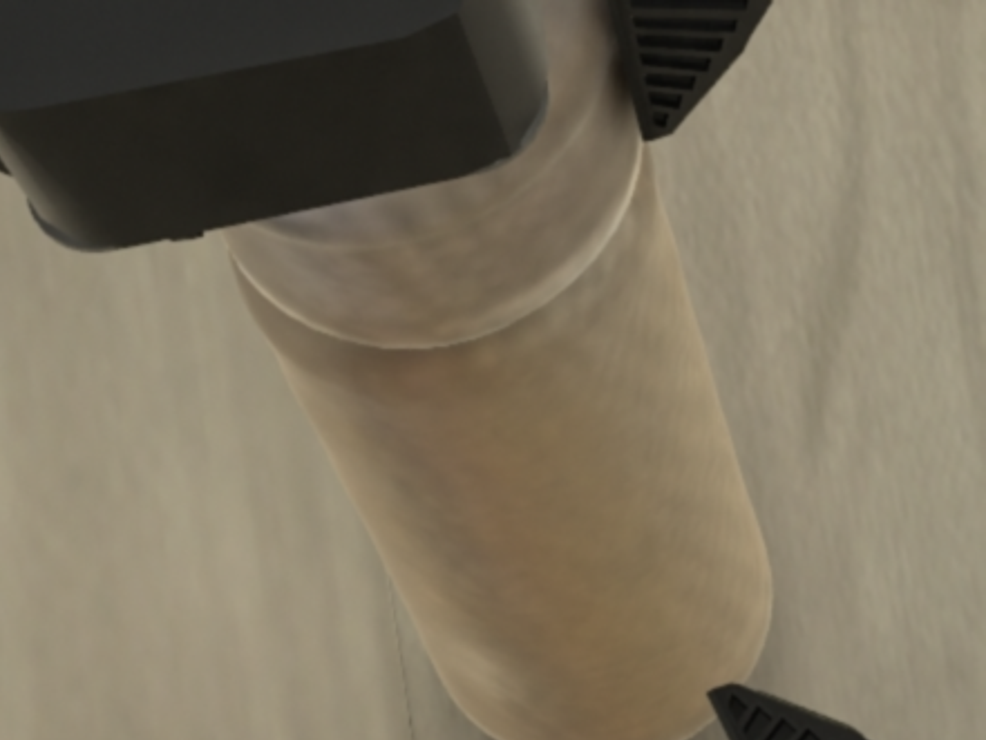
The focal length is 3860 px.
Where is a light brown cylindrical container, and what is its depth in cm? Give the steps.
Position in the image: (640, 584)
Opposite edges: (364, 523), (724, 419)
Apparent span = √((724 − 364)² + (523 − 419)²) = 375 px
True span ≈ 6.2 cm
Distance from the camera = focal length × true span / apparent span = 3860 × 6.2 / 375 = 63.8 cm
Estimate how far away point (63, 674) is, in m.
0.76
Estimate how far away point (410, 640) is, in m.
0.75
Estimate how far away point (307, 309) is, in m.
0.55
